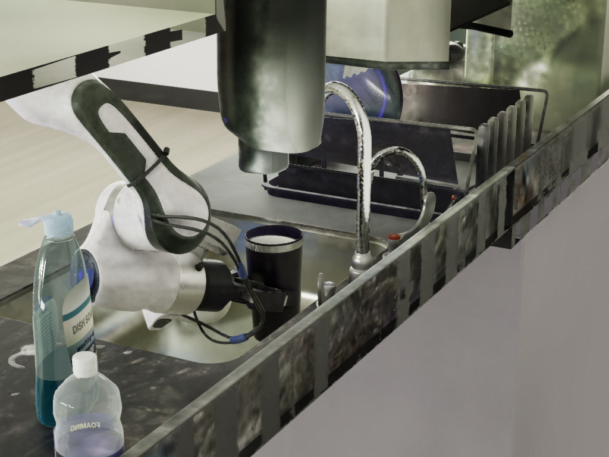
From the viewpoint of this photo, the faucet spout seen at (362, 149) is 1.71 metres away.
Out of the clear soap bottle seen at (66, 298) and the surface at (592, 19), closest to the camera is the clear soap bottle seen at (66, 298).
The Euclidean distance from the clear soap bottle seen at (66, 298) to the surface at (361, 348) measures 0.42 metres.
In this image, the depth of the surface at (221, 284) is roughly 1.83 metres.
